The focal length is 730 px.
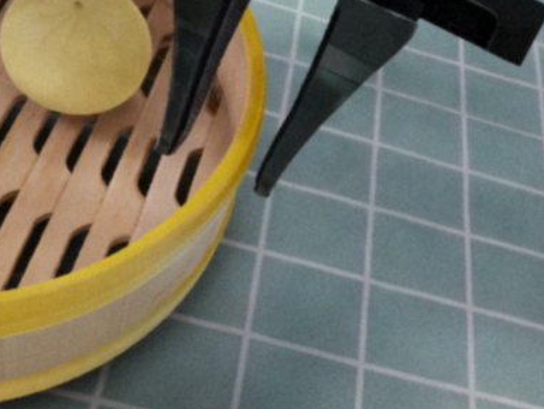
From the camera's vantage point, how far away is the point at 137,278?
0.705 ft

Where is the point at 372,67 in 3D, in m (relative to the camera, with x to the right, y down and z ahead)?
(0.029, -0.040, 0.214)

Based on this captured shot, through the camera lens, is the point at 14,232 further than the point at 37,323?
Yes

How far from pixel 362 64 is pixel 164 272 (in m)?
0.090

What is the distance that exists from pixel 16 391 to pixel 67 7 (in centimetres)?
13.2

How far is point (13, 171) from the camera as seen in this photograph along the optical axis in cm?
25.9

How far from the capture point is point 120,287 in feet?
0.695

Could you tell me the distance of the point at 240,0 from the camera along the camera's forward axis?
9.36 inches

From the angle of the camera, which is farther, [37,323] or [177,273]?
[177,273]

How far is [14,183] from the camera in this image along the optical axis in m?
0.256

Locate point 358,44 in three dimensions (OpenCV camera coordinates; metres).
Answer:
(0.024, -0.045, 0.210)

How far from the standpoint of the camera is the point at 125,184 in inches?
10.60

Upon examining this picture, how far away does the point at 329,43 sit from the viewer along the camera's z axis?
21.2 cm

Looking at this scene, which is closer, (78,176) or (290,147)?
(290,147)

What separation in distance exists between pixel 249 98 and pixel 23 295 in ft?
0.348

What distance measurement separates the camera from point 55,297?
198 millimetres

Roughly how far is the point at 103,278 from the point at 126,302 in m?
0.027
